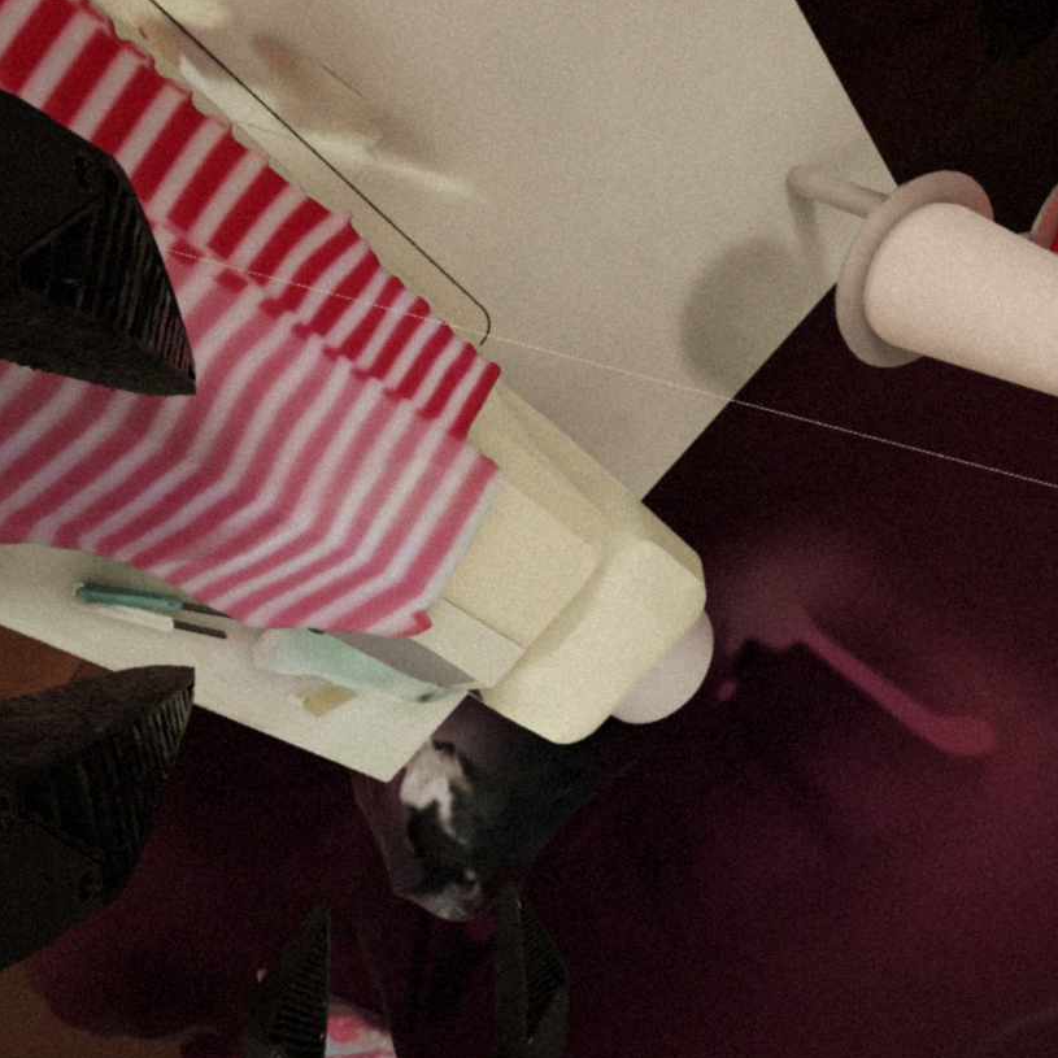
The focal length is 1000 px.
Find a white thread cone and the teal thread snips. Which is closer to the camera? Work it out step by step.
White thread cone: at (1053, 304), depth ≈ 39.6 cm
Teal thread snips: at (107, 602), depth ≈ 56.5 cm
Comparison: 39.6 < 56.5
Answer: white thread cone
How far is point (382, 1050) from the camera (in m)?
1.261
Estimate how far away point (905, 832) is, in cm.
84.2
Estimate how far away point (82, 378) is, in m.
0.174
